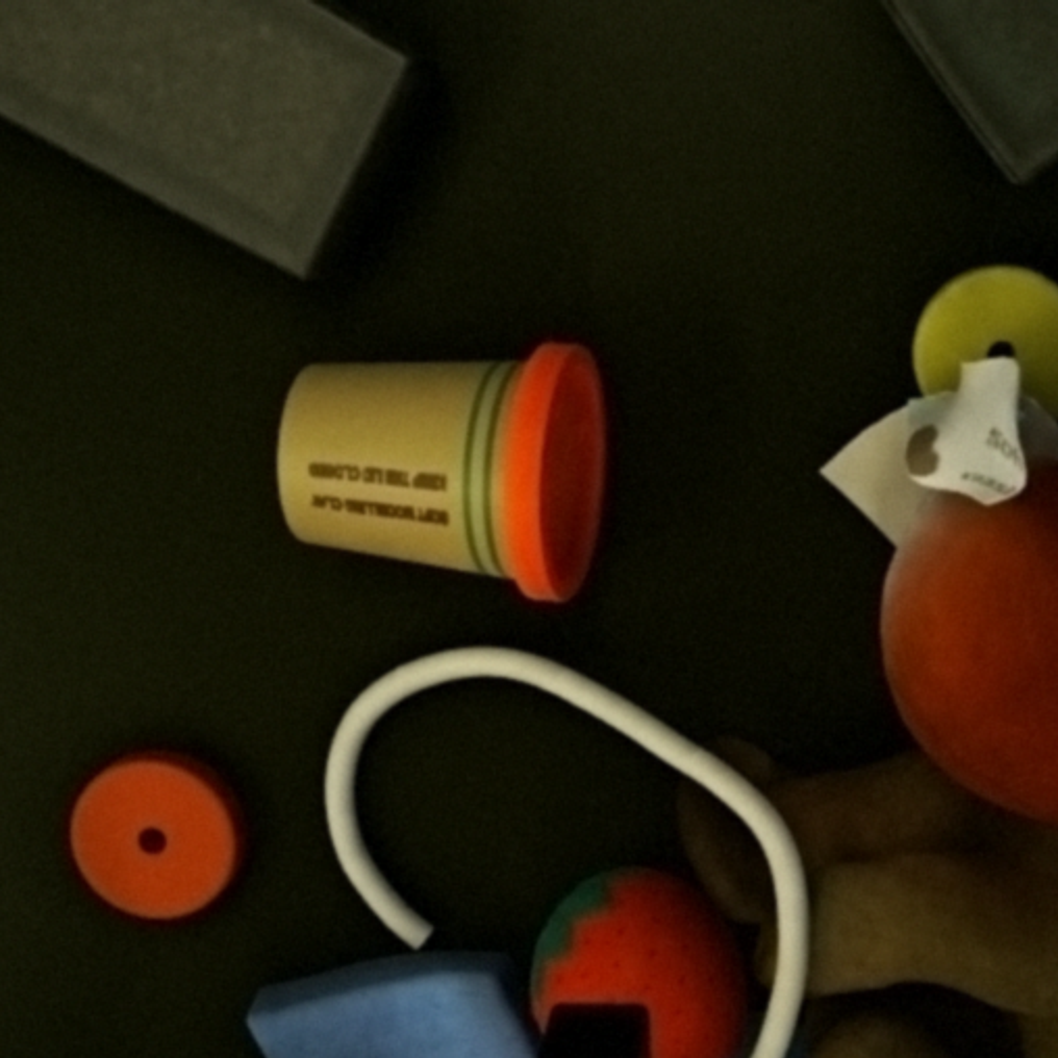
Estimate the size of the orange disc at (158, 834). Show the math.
True span ~ 3.7 cm
Edges: (99, 774), (218, 894)
Span in pixels = sqrt((218 - 99)**2 + (894 - 774)**2) = 169 px
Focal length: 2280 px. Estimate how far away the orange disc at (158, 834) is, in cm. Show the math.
Distance from the camera = focal length * true span / span in pixels = 2280 * 3.7 / 169 = 49.9 cm
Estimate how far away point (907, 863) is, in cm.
47.8
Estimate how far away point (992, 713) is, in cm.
44.0
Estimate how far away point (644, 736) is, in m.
0.485
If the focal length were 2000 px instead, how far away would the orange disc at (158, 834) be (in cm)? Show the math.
Distance from the camera = focal length * true span / span in pixels = 2000 * 3.7 / 169 = 43.8 cm
